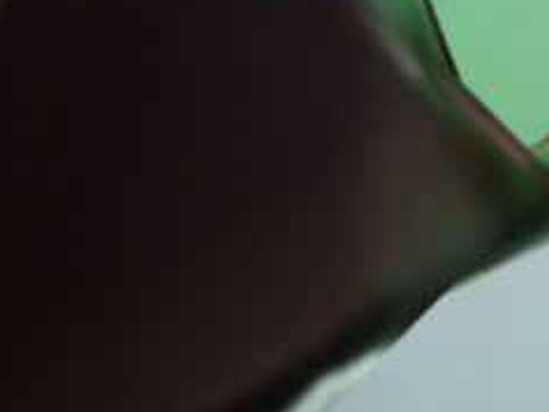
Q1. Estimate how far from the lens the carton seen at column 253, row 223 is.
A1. 32 cm

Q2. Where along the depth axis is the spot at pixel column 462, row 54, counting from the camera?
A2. 50 cm

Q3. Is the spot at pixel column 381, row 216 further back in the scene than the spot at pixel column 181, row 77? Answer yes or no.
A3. yes

